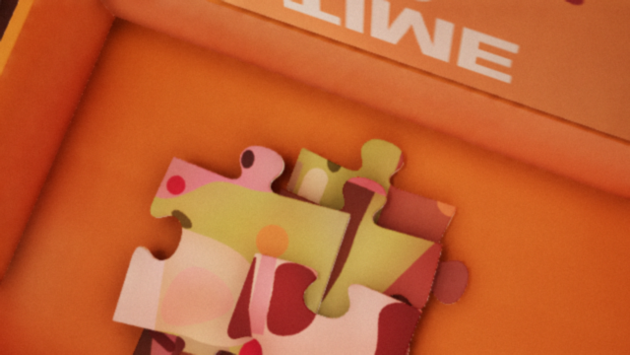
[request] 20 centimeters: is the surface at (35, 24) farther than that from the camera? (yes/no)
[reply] yes
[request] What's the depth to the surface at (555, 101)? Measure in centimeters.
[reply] 27.0
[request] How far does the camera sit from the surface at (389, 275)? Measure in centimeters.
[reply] 32.4
